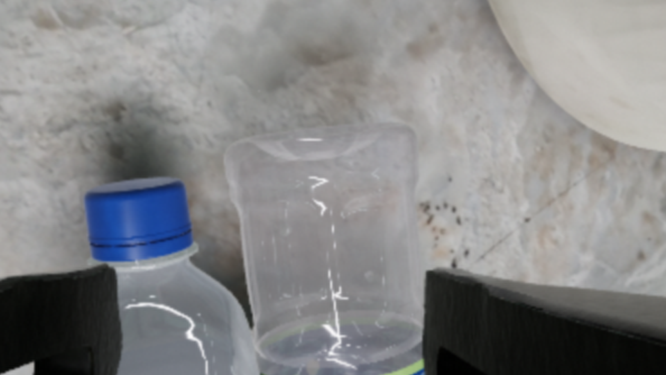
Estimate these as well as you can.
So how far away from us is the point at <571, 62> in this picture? The point at <571, 62> sits about 275 millimetres away.
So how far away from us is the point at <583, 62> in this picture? The point at <583, 62> sits about 268 millimetres away.
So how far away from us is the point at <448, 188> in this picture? The point at <448, 188> sits about 302 millimetres away.
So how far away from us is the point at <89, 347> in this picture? The point at <89, 347> sits about 90 millimetres away.
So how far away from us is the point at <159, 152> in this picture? The point at <159, 152> sits about 258 millimetres away.
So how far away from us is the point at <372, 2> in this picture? The point at <372, 2> sits about 282 millimetres away.
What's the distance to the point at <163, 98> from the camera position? That's 257 millimetres.
